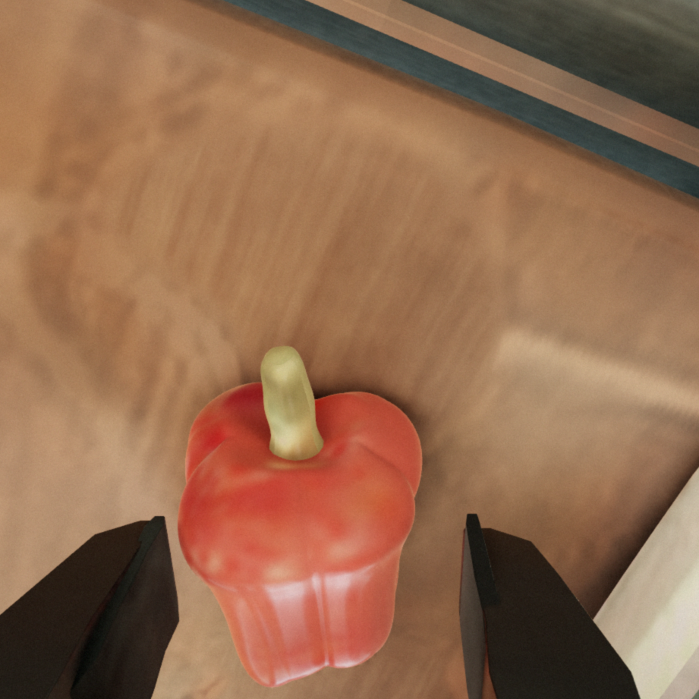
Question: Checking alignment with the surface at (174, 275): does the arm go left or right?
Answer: left

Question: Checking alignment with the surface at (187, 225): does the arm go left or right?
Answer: left

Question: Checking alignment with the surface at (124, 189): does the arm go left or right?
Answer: left

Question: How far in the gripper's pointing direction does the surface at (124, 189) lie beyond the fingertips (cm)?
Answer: about 3.6 centimeters

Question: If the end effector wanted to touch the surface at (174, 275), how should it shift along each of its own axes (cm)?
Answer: 3.2 centimeters left, 4.2 centimeters up, 3.6 centimeters forward

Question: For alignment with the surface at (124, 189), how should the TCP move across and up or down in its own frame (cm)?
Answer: 4.0 centimeters left, 6.0 centimeters up

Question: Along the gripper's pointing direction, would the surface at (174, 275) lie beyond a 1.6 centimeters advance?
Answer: yes

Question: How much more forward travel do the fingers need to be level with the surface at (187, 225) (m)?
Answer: about 0.036 meters

